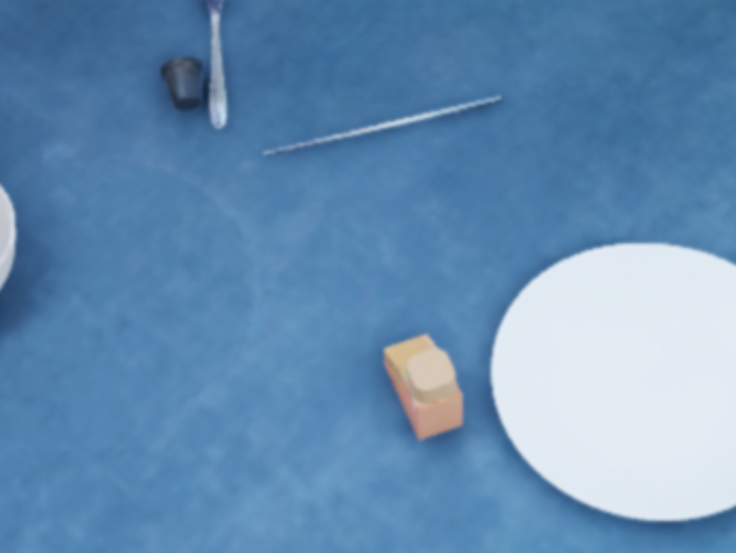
The distance separating the white plate at (679, 432) and point (600, 37) is roughly 0.3 metres.
From the viewpoint of this photo, the white plate at (679, 432) is 1.2 metres away.
As for point (734, 534) and point (600, 37), the farther away is point (600, 37).
The 3D distance between point (564, 378) and the orange block at (421, 366) comes to 0.1 metres.
The distance from the camera to the orange block at (421, 366) is 1.2 metres.
Point (114, 396) has a depth from the camera of 1.3 metres.
The estimated depth of point (201, 389) from the camera is 1.3 metres.
The vector from point (734, 534) to point (201, 389) has a length of 0.4 metres.
